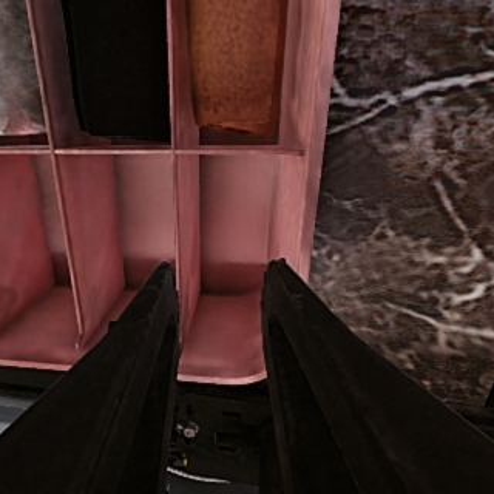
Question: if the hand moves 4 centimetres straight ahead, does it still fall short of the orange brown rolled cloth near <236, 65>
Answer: Yep.

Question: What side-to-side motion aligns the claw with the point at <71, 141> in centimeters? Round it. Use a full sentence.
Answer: Compared with the fingertips, the point at <71, 141> sits off to the side by 8 centimetres to the left.

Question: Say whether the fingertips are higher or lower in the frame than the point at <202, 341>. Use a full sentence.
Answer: In the frame, the fingertips appear higher than the point at <202, 341>.

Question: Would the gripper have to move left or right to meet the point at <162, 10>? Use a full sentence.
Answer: Compared with the jaws, the point at <162, 10> is off to the left.

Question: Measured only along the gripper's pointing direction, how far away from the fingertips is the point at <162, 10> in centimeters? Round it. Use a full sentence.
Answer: The fingertips would draw level with the point at <162, 10> after a forward move of 11 centimetres.

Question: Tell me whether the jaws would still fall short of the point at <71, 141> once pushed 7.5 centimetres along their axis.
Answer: Yep.

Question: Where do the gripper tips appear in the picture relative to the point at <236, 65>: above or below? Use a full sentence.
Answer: In the picture, the gripper tips are below the point at <236, 65>.

